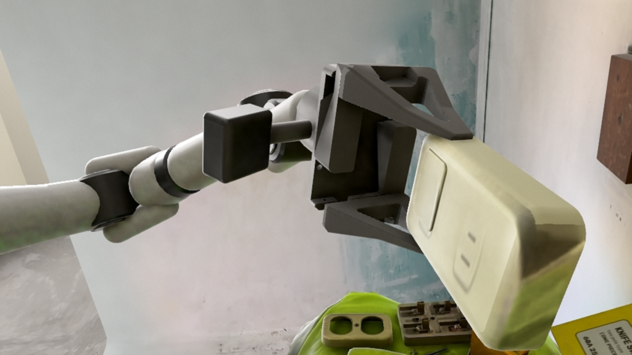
The real-world distance between the cream double socket cover plate at (386, 339) and pixel (616, 155) is approximately 0.350 m.
The real-world distance between pixel (528, 144) and pixel (308, 114) is approximately 0.761 m.
The real-world distance between pixel (147, 201) and pixel (76, 103) is approximately 1.161 m.
